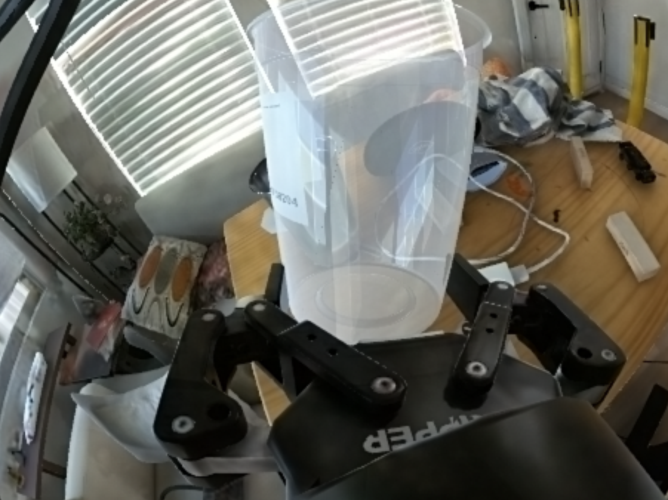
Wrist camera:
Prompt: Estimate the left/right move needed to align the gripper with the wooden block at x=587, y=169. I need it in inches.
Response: My estimate is 10.8 in to the right.

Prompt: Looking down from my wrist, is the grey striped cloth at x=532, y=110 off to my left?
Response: No.

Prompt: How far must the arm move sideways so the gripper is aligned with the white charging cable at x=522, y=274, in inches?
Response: Roughly 5.8 in to the right.

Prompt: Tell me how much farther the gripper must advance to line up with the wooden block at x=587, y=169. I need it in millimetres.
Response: Estimated 94 mm.

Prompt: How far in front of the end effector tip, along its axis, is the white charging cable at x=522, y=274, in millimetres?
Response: 40 mm ahead.

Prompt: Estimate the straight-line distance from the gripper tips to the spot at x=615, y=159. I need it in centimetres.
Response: Roughly 38.0 cm.

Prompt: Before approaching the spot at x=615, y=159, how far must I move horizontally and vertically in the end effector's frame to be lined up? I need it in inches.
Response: The in-plane displacement from the gripper axis to the spot at x=615, y=159 amounts to 14.1 in to the right and 2.4 in up.

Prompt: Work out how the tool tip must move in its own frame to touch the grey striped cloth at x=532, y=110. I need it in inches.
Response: It's 9.7 in to the right, 4.2 in up and 6.8 in forward in the gripper's frame.

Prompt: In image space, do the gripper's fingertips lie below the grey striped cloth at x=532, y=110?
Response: Yes.

